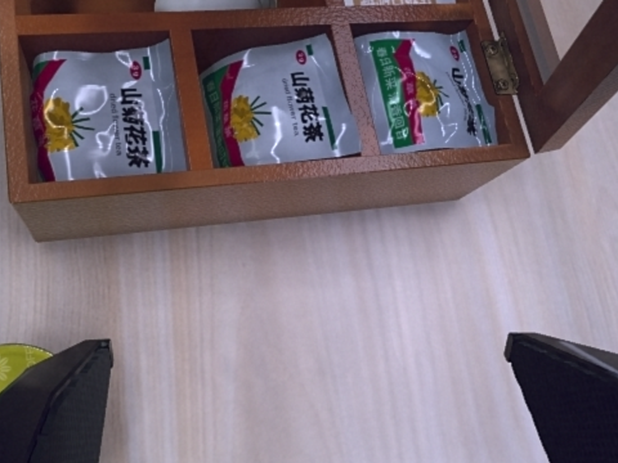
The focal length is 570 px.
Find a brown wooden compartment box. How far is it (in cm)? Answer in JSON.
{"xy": [550, 88], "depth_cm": 19.4}
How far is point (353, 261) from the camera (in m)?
0.250
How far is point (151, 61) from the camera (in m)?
0.215
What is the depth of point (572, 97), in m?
0.180
